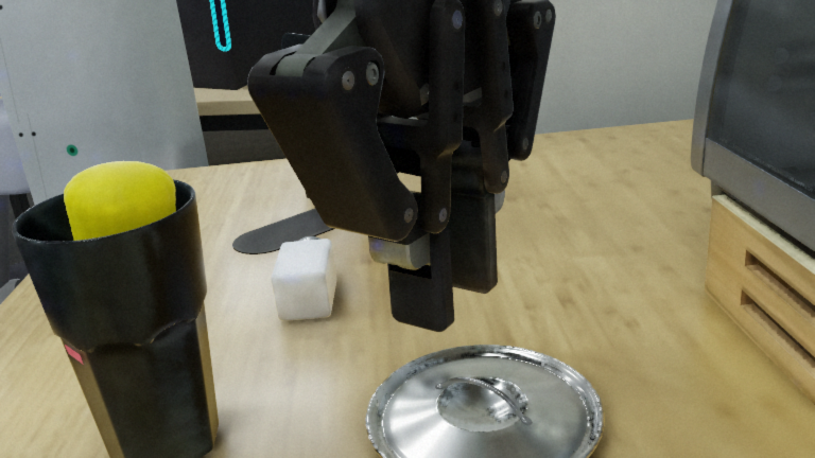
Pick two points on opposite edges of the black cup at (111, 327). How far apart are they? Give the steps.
Physical size ≈ 6.6 cm
Endpoints: (54, 334), (205, 316)
Size in the image = √((205 - 54)² + (334 - 316)²) = 152 px
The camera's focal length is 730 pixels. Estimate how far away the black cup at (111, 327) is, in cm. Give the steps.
Depth = focal length · physical size / size in the image = 730 · 6.6 / 152 = 31.7 cm
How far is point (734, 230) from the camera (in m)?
0.423
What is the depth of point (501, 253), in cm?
55.0
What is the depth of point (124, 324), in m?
0.310
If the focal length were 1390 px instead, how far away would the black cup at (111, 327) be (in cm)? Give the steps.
Depth = focal length · physical size / size in the image = 1390 · 6.6 / 152 = 60.4 cm
